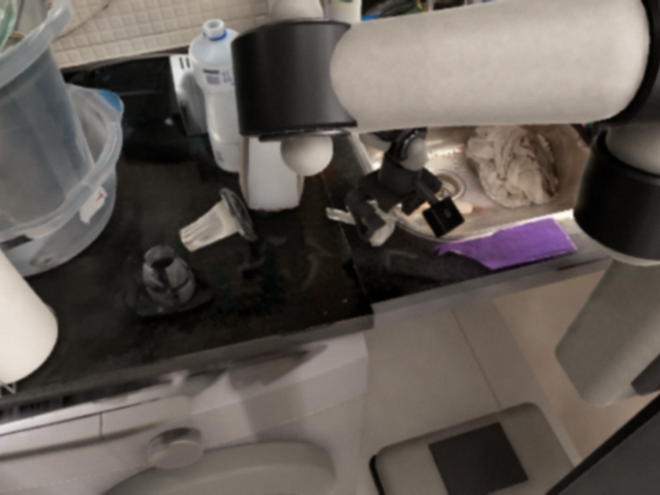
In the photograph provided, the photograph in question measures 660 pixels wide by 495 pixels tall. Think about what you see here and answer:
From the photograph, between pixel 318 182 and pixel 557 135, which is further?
pixel 557 135

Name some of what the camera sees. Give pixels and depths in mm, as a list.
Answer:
- black hollow fitting (156, 282): 716 mm
- grey rag (525, 165): 1120 mm
- purple wavy cloth (528, 235): 832 mm
- white pleated filter (217, 226): 792 mm

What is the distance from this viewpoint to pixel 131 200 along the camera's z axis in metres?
0.90

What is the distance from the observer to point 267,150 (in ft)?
2.60

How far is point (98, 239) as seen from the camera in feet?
2.77

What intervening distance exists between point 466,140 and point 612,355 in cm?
77.9

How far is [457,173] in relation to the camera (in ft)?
4.06

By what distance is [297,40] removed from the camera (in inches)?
12.28

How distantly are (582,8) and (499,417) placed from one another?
4.286 feet

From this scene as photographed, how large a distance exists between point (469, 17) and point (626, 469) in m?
0.62

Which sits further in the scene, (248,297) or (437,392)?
(437,392)

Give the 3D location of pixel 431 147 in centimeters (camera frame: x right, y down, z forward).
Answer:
(23.6, -23.3, 126.9)

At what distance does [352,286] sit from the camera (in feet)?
2.56

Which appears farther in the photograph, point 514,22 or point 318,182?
point 318,182

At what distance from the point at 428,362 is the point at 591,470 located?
98.3 centimetres

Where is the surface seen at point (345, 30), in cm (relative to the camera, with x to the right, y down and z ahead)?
(0.9, -12.9, 32.3)

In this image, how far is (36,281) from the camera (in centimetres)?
79.6

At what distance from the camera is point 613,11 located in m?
0.30
